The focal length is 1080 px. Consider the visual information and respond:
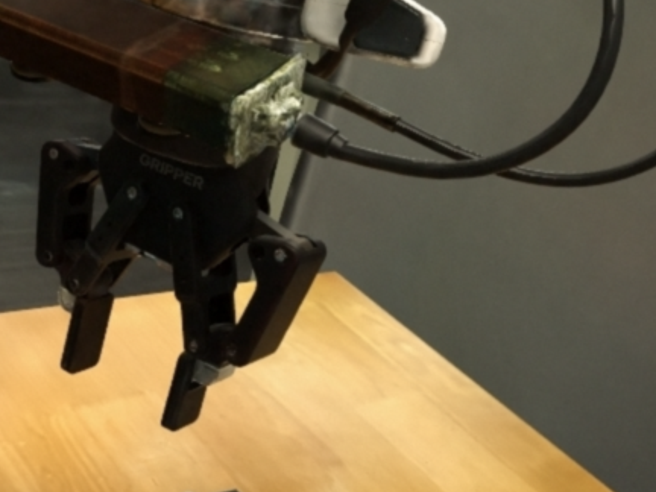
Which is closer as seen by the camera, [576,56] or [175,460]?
[175,460]

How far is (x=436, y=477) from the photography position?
85.3cm

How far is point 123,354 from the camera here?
2.957ft

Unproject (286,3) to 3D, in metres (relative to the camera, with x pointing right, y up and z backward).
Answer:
(-0.016, 0.092, -0.408)

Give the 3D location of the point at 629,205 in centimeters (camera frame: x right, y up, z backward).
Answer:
(29.2, 3.9, -107.9)

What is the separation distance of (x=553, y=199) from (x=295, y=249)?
77.0cm

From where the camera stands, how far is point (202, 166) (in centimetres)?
44.5

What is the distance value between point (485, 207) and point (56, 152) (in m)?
0.820

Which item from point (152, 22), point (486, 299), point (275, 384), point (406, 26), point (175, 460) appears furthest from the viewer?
point (486, 299)

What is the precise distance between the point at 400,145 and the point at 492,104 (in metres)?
0.167

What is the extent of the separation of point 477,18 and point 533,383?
0.411 metres

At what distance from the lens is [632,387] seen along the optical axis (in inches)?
42.80

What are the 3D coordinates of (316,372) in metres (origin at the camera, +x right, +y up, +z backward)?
(-0.010, -0.112, -0.952)

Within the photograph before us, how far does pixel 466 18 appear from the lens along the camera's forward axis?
1249mm

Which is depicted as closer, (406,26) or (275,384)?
(406,26)

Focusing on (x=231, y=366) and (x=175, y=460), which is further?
(x=175, y=460)

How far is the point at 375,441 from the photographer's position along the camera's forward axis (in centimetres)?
87.8

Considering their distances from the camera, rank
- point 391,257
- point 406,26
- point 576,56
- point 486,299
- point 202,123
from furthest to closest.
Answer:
point 391,257 > point 486,299 > point 576,56 > point 406,26 > point 202,123

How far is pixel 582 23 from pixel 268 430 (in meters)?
0.546

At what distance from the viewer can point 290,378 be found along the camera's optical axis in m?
0.932

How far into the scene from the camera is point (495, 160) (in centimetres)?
31.4

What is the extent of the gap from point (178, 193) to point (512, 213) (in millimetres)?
798

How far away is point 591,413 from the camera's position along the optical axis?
113.0 centimetres
